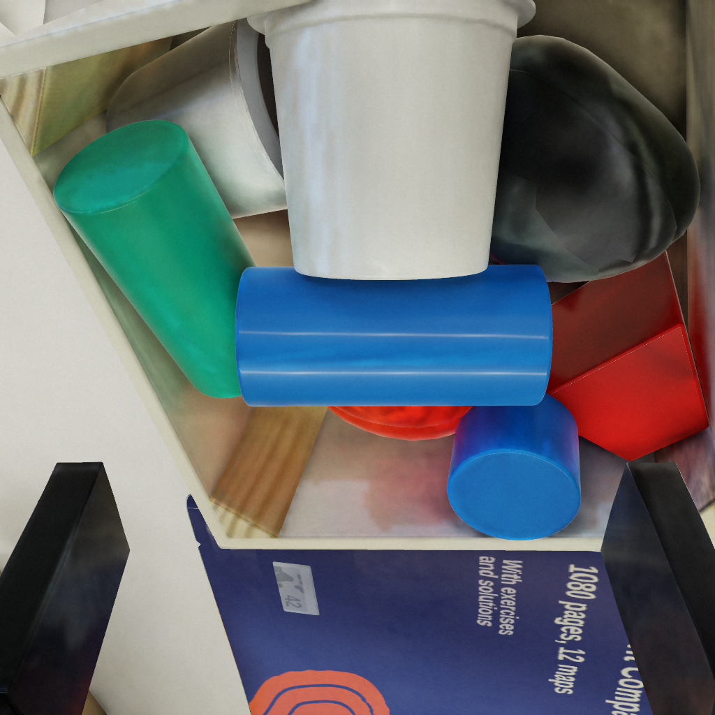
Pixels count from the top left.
<question>How much extra depth does pixel (327,593) have over the green cylinder at (177,276)? Roughly is fine.</question>
<answer>9 centimeters</answer>
<question>How much extra depth does pixel (264,447) have over the blue cylinder at (497,472)? Roughly is fine.</question>
<answer>5 centimeters</answer>
<question>How much extra depth does pixel (627,695) have over pixel (247,15)? Roughly is fine.</question>
<answer>12 centimeters</answer>
<question>How much extra depth does pixel (409,649) have over pixel (603,439)? Roughly is fine.</question>
<answer>7 centimeters</answer>
